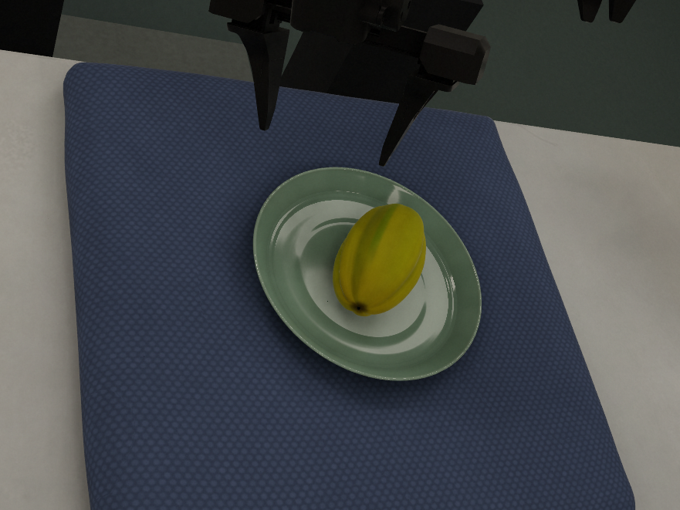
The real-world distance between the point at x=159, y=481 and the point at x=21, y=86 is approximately 15.1 in.
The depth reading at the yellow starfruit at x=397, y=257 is 25.9 in.
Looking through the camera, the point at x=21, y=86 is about 29.8 in away.
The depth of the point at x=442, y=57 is 22.1 in.
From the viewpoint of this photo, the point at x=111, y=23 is 73.8 in away.
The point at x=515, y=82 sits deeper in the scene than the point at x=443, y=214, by 60.9 in.
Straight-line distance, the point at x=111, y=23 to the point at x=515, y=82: 42.0 in.
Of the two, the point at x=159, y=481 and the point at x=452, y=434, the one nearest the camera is the point at x=159, y=481.
